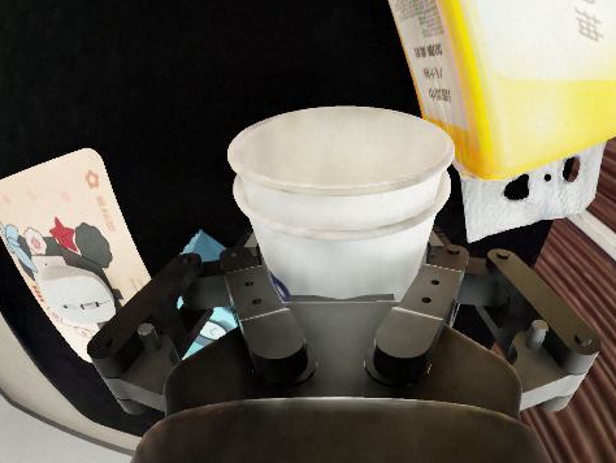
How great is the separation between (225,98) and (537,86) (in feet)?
0.57

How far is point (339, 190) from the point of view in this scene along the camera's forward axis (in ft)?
0.23

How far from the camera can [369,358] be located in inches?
2.63

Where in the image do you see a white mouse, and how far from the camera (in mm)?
(59, 289), 242 mm

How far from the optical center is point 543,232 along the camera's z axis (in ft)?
0.78

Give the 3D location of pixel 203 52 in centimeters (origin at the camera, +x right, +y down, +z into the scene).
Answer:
(-6.8, -10.8, 16.9)

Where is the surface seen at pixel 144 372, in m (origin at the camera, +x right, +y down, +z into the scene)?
(-0.044, 0.038, 0.072)

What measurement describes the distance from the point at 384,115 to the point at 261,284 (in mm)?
83

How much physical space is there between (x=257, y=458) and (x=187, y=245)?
0.23m

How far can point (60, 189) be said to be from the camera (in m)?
0.22

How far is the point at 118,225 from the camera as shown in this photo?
233 millimetres

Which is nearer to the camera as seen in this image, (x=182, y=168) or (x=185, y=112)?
(x=185, y=112)

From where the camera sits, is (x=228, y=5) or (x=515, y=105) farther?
(x=228, y=5)

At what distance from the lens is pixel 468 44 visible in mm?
96

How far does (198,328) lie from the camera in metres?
0.11

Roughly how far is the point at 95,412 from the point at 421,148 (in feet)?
2.30

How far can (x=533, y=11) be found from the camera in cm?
8.1

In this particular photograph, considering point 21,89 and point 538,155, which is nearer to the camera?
point 538,155
